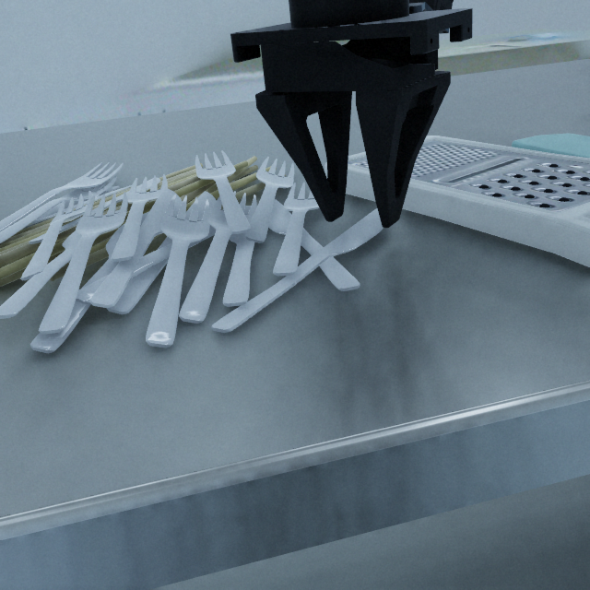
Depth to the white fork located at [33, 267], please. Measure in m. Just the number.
0.325
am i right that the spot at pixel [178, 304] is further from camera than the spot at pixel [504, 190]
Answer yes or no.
No.
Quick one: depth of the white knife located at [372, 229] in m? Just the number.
0.371
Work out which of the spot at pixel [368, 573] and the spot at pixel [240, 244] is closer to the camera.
spot at pixel [240, 244]
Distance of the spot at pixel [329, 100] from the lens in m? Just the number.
0.359
